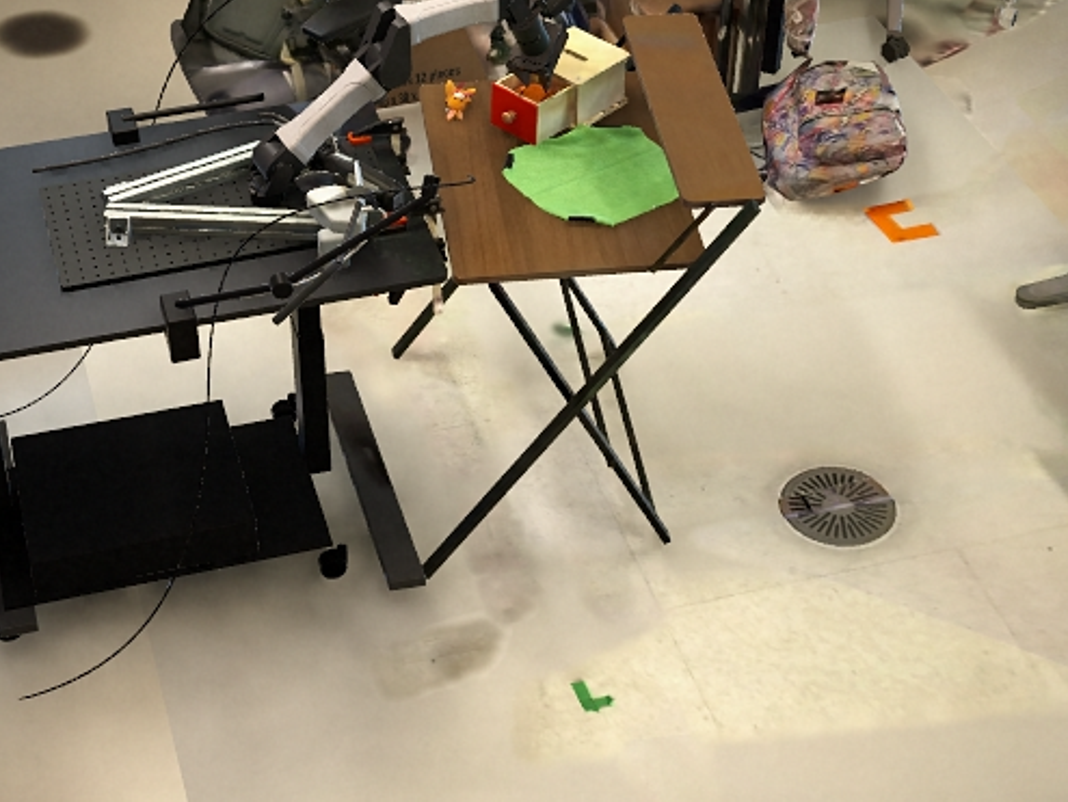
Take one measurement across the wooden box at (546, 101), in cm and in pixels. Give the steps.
Real size ≈ 27.4 cm
Edge pixels: (506, 131), (620, 49)
Apparent size = √((620 - 506)² + (131 - 49)²) = 140 px
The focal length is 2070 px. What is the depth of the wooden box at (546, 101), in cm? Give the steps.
Distance from the camera = focal length × real size / apparent size = 2070 × 27.4 / 140 = 405.1 cm
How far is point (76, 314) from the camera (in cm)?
346.4
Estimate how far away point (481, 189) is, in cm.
379.1
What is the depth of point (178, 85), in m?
5.430
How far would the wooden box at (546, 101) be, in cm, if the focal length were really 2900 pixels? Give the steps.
Distance from the camera = focal length × real size / apparent size = 2900 × 27.4 / 140 = 567.6 cm
